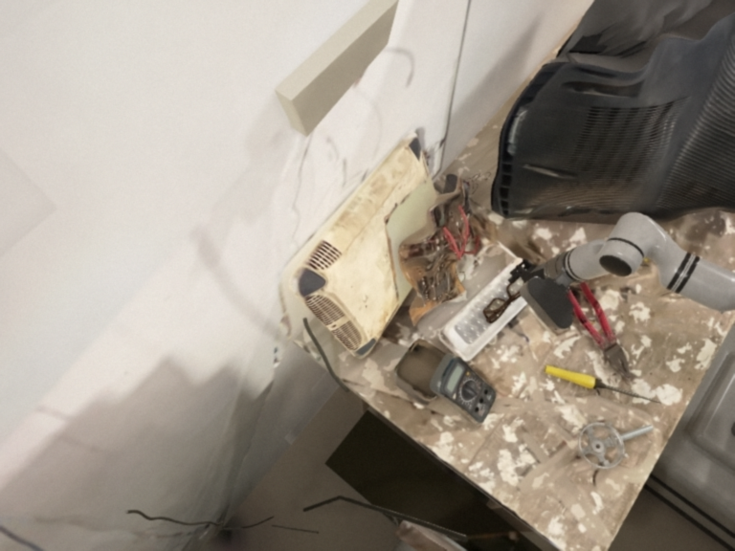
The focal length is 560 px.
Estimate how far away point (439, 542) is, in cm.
87.9
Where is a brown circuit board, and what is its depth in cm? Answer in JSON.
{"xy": [434, 251], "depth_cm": 108.6}
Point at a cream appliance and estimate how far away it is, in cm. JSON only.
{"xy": [361, 264], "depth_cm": 99.7}
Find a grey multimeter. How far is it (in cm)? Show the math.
Location: (469, 389)
Endpoints: (450, 404), (476, 374)
Size in pixels = √((476 - 450)² + (404 - 374)²) = 40 px
Actual size ≈ 7.7 cm
Distance from the camera = focal length × actual size / size in pixels = 560 × 7.7 / 40 = 107.8 cm
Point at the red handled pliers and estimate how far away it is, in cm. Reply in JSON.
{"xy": [616, 355], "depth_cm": 111.7}
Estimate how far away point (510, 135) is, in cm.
101.6
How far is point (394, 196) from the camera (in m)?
1.005
